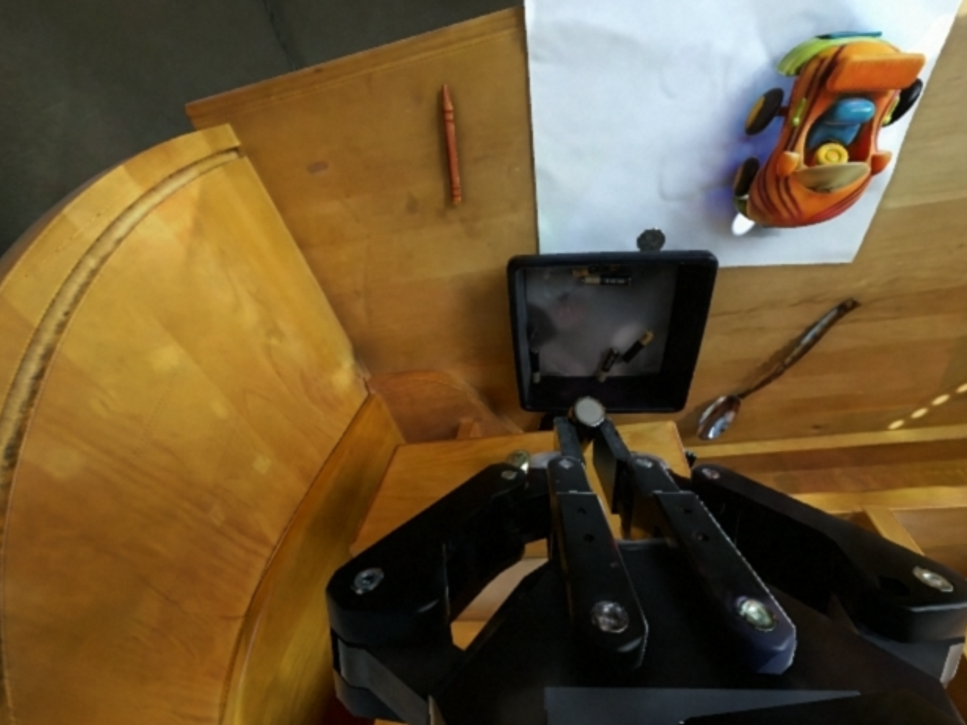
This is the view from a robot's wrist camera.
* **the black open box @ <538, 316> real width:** 6.7 in
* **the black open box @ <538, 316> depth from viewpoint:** 15.5 in
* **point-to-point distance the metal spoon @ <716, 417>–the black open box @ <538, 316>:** 9.7 in
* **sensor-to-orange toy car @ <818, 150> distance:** 10.3 in
